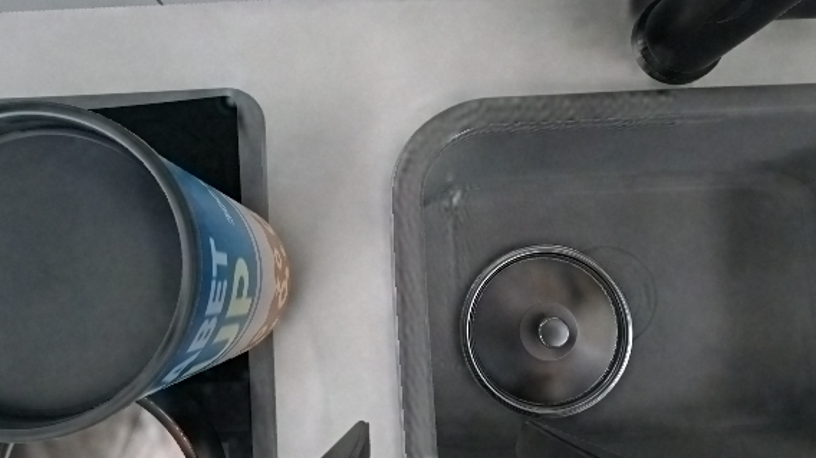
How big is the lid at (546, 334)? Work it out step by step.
Actual size ≈ 9.6 cm
Edges: (546, 244), (546, 419)
Size in the image = 419 - 244 = 175 px
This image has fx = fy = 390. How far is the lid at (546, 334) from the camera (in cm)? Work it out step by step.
Depth = focal length × actual size / size in the image = 390 × 9.6 / 175 = 21.4 cm
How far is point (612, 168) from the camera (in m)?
0.209
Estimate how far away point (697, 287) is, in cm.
22.4
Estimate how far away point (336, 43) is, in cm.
16.3
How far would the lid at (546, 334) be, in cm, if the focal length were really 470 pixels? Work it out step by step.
Depth = focal length × actual size / size in the image = 470 × 9.6 / 175 = 25.8 cm
